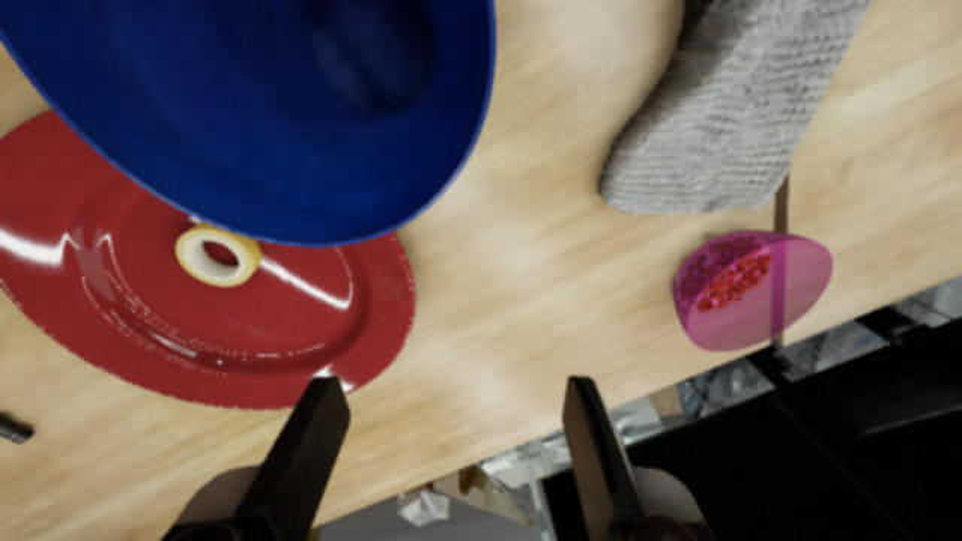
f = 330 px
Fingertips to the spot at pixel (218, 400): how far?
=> around 30.0 cm
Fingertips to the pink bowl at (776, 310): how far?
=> around 34.7 cm
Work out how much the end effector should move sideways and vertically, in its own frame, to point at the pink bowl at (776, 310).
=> 28.4 cm right, 9.4 cm down
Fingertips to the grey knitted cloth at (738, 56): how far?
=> around 21.3 cm
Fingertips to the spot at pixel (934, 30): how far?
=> around 38.1 cm
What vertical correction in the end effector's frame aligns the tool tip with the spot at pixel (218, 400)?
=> 15.5 cm down
